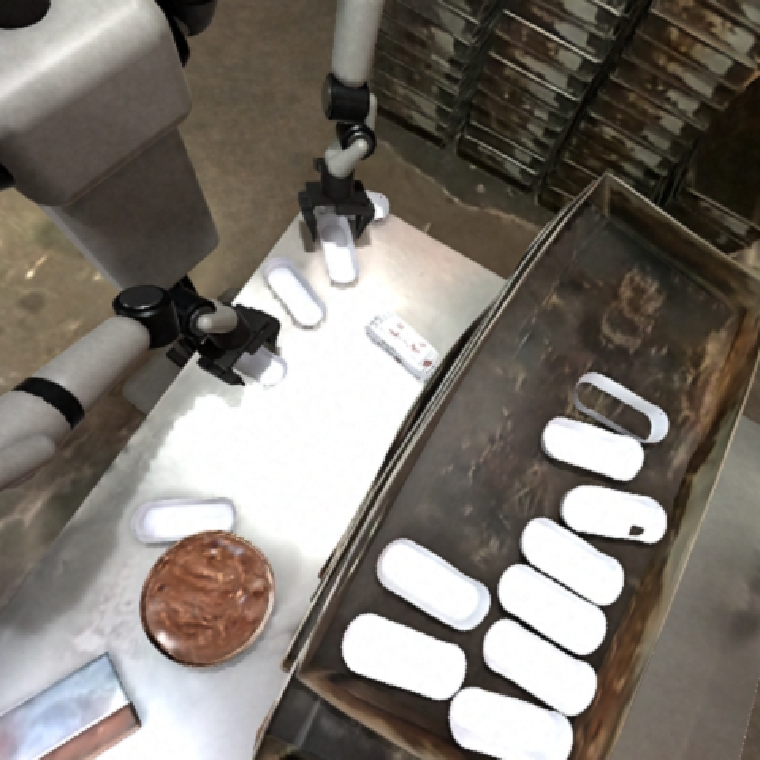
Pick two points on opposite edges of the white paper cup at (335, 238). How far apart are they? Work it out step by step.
Physical size ≈ 14.7 cm
Edge pixels: (330, 213), (345, 284)
Size in the image = √((345 − 330)² + (284 − 213)²) = 73 px
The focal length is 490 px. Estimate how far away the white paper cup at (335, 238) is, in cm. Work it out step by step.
Distance from the camera = focal length × physical size / size in the image = 490 × 14.7 / 73 = 98.7 cm
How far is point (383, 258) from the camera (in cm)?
99.2
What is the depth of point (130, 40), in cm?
42.3
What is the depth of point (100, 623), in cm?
73.3
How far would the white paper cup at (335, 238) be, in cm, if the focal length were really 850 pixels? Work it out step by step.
Distance from the camera = focal length × physical size / size in the image = 850 × 14.7 / 73 = 171.2 cm
